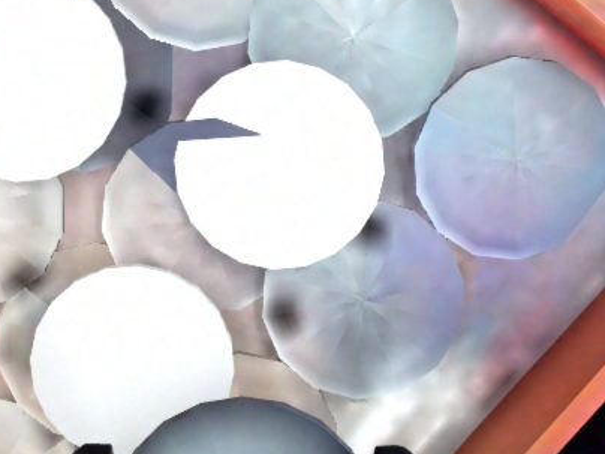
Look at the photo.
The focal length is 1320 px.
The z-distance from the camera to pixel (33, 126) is 16.4 centimetres.
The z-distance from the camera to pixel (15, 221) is 16.7 centimetres.
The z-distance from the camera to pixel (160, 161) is 16.6 centimetres.
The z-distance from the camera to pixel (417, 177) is 16.7 centimetres.
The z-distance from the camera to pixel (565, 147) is 16.9 centimetres.
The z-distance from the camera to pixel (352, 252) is 17.0 centimetres.
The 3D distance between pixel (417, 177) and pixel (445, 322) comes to 2.0 centimetres.
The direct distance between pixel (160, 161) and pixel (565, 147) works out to 5.1 centimetres.
